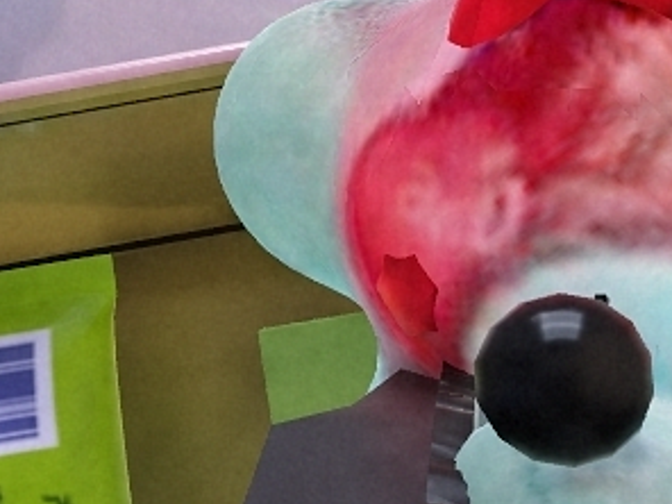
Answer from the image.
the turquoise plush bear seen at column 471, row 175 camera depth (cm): 10
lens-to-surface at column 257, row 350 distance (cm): 23
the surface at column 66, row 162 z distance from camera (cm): 19
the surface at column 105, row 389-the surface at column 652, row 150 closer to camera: surface at column 652, row 150
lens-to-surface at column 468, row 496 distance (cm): 9
